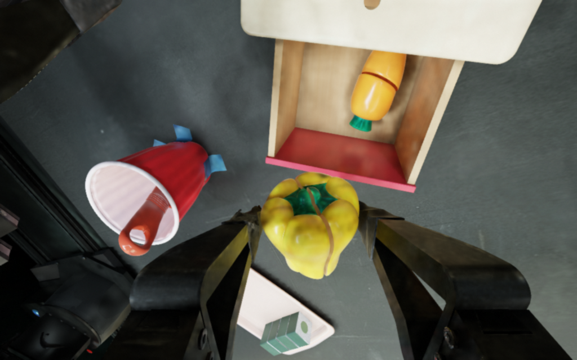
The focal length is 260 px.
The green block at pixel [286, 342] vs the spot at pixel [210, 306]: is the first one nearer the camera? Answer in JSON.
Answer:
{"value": false}
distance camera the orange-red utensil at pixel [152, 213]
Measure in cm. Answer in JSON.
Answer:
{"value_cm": 21.3}
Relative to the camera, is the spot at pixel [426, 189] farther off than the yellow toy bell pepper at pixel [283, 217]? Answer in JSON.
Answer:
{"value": true}
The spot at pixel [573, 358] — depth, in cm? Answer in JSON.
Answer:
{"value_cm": 36.0}
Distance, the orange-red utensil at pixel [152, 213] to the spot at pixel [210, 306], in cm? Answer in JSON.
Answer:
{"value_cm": 13.9}
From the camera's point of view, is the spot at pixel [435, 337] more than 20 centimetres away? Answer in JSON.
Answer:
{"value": false}
